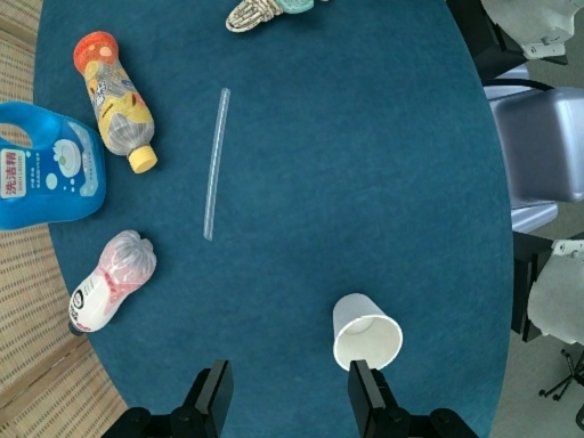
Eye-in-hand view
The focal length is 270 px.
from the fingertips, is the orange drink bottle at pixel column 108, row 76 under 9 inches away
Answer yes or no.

No.

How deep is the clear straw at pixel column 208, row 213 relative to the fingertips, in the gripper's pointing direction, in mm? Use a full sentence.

Along the tool axis, the clear straw at pixel column 208, row 213 sits beyond the tool tip by 199 millimetres.

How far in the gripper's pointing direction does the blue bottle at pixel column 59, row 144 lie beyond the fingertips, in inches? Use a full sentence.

The gripper's remaining advance to be level with the blue bottle at pixel column 59, row 144 is 4.9 inches.

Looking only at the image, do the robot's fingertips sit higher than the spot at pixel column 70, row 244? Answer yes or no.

No.

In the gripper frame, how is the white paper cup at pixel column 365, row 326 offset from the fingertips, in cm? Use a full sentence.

Move the gripper 9.7 centimetres to the right, 8.4 centimetres down and 20.2 centimetres forward.

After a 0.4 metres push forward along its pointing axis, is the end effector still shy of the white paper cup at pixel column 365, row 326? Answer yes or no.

No.

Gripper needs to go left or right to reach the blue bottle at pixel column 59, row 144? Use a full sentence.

For alignment with the blue bottle at pixel column 59, row 144, the direction of travel is left.

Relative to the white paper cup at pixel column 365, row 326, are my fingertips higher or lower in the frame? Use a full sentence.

In the frame, the fingertips appear lower than the white paper cup at pixel column 365, row 326.

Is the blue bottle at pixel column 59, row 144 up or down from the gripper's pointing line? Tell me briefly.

Move up.

